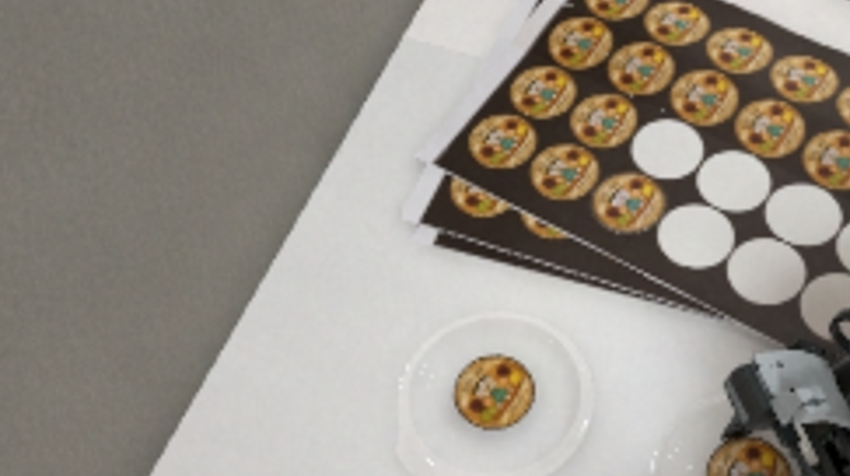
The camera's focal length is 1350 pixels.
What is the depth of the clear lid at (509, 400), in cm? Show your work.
Real size ≈ 15.2 cm
Edge pixels: (399, 400), (594, 400)
Apparent size = 594 − 399 = 195 px
Depth = focal length × real size / apparent size = 1350 × 15.2 / 195 = 105.2 cm
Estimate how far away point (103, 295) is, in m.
0.901
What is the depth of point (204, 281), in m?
1.033
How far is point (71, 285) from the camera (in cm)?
86.2
